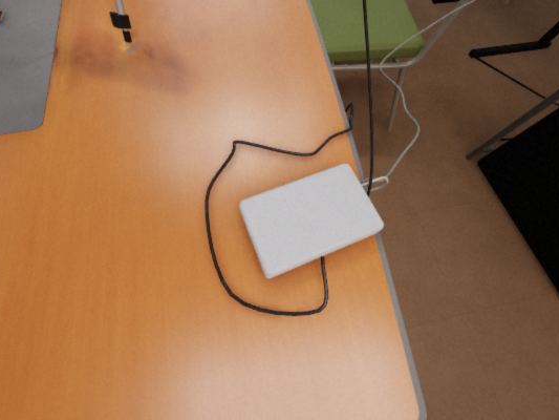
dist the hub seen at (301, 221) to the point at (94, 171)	28.3 cm
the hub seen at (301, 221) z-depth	26.4 cm
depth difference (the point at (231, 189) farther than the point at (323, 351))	6.1 cm
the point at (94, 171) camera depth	30.7 cm
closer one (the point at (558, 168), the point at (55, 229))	The point at (55, 229)
